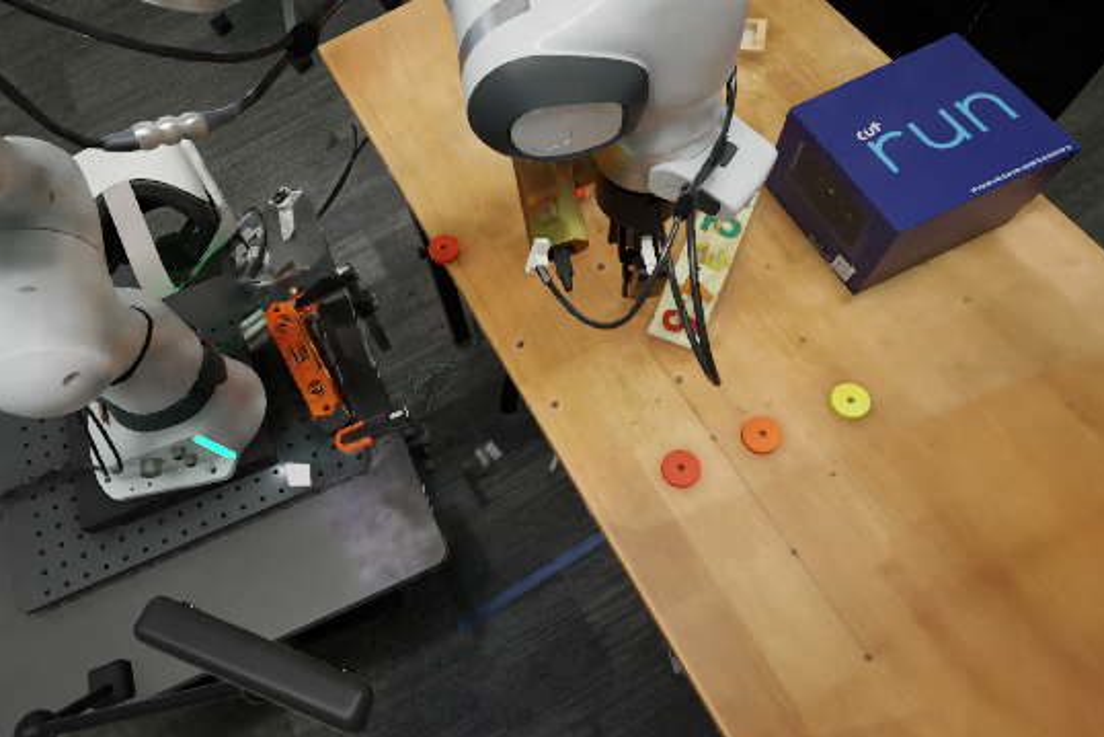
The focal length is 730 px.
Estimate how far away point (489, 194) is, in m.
0.893
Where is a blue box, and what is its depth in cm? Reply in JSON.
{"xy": [961, 128], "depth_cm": 69.5}
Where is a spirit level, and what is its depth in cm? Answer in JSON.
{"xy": [314, 378], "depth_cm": 90.9}
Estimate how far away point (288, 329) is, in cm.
94.3
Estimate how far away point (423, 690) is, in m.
1.481
